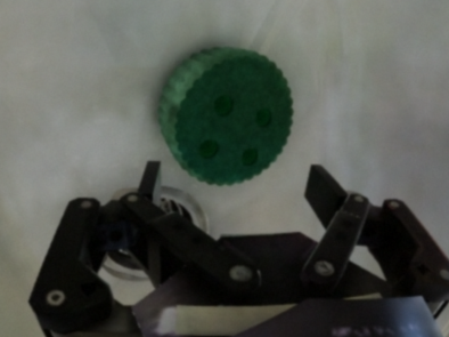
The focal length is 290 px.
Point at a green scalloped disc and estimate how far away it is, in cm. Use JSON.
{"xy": [217, 134], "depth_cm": 19.3}
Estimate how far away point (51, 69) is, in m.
0.180
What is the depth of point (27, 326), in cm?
18.6
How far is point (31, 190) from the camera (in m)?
0.205
